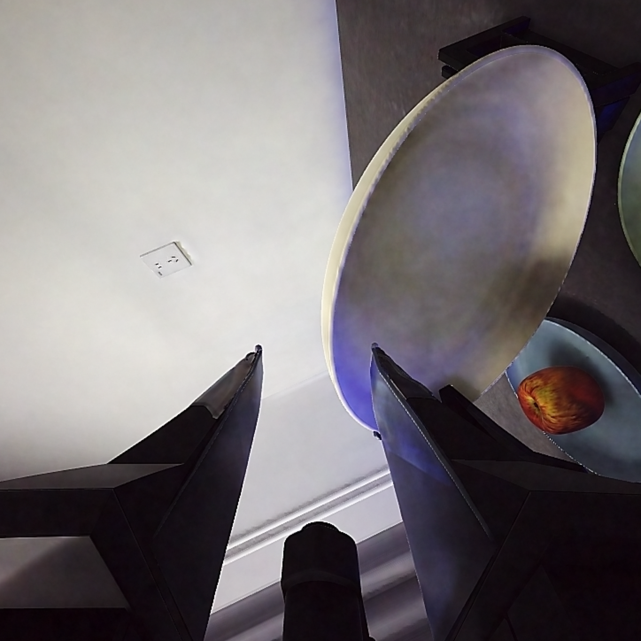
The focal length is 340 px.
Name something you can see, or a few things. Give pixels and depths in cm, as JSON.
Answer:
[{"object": "red apple", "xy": [570, 403], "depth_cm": 34.8}, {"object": "cream plate", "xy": [451, 173], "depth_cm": 16.7}]

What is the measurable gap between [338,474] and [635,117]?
1.543 metres

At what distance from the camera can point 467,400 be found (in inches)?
8.91

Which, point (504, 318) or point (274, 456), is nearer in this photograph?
point (504, 318)

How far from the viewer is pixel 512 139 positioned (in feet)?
0.589

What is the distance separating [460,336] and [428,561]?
0.602 feet

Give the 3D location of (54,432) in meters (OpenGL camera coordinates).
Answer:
(-0.993, -0.416, -1.239)

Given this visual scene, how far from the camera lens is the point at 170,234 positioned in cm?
76.7

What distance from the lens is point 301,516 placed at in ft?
4.816

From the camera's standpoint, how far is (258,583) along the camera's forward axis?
137.7 centimetres

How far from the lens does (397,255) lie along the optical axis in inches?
6.71

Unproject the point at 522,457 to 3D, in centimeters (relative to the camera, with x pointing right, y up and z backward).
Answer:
(12.3, -8.3, -20.9)

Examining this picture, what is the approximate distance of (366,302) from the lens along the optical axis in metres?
0.173

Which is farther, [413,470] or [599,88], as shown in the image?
[599,88]

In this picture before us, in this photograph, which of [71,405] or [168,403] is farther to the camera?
[168,403]

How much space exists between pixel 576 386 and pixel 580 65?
28.5 cm

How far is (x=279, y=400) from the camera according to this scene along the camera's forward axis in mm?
1733

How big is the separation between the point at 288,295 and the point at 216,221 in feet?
1.296
